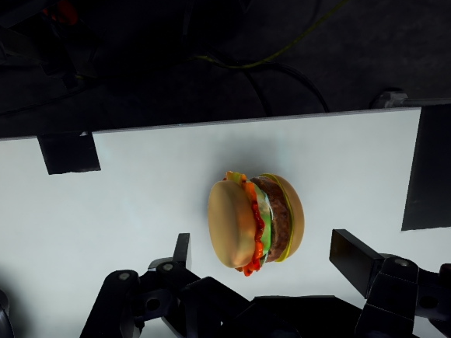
Q: the toy hamburger, width
A: 7.6 centimeters
